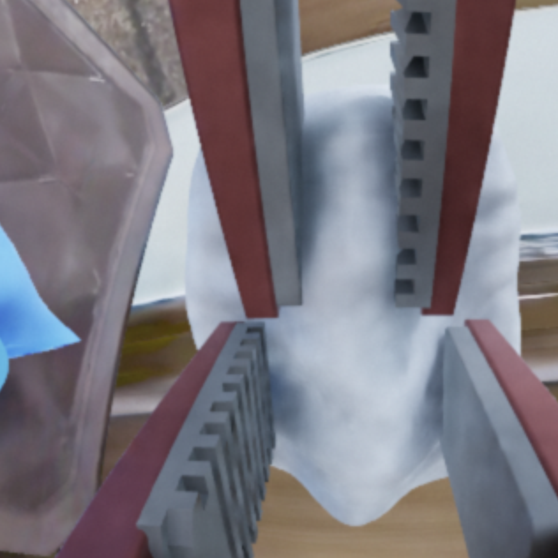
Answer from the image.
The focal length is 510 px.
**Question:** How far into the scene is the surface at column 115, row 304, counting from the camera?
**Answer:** 11.3 in

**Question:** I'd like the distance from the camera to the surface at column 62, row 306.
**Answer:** 10.0 in

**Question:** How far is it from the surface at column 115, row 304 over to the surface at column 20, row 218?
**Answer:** 3.0 in

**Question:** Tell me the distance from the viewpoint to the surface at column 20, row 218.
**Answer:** 9.4 in

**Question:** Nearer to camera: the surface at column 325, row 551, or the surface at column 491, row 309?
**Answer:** the surface at column 491, row 309

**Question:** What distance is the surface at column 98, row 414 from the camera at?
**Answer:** 10.1 in

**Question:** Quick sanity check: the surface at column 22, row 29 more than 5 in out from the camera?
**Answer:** yes

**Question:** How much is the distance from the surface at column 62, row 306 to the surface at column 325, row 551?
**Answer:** 10.9 in

